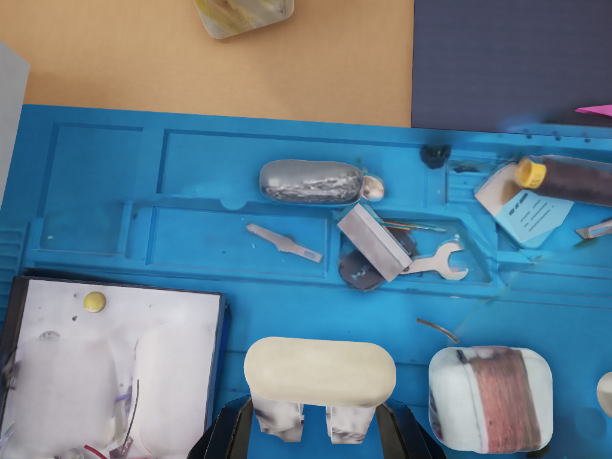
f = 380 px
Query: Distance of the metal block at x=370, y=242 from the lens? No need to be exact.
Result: 7 inches.
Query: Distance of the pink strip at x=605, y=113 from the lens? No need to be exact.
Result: 8 inches.
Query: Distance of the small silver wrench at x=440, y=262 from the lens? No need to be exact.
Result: 8 inches.
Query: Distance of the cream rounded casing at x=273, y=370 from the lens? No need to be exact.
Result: 5 inches.
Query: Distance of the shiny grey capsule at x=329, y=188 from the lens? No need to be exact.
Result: 7 inches.
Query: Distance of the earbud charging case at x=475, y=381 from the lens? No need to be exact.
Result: 6 inches.
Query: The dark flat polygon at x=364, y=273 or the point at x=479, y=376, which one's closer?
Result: The point at x=479, y=376.
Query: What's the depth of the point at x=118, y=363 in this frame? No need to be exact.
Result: 7 inches.
